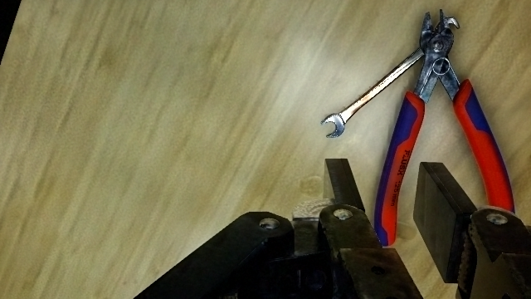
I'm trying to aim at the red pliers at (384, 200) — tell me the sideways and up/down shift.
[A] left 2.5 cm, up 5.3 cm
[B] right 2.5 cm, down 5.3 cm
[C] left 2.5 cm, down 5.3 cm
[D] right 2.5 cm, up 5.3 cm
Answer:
B
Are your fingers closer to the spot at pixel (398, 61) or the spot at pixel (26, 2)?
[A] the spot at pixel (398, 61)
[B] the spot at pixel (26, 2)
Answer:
A
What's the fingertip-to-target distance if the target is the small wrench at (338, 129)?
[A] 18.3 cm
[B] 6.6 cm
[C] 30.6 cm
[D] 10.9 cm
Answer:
D
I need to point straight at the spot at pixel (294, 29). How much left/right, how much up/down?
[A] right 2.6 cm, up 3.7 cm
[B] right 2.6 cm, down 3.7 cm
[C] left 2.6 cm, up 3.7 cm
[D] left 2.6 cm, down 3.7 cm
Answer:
C
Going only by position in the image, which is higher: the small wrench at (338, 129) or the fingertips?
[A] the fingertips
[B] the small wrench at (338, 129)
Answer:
B
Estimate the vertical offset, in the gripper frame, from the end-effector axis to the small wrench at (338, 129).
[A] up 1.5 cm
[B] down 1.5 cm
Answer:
B
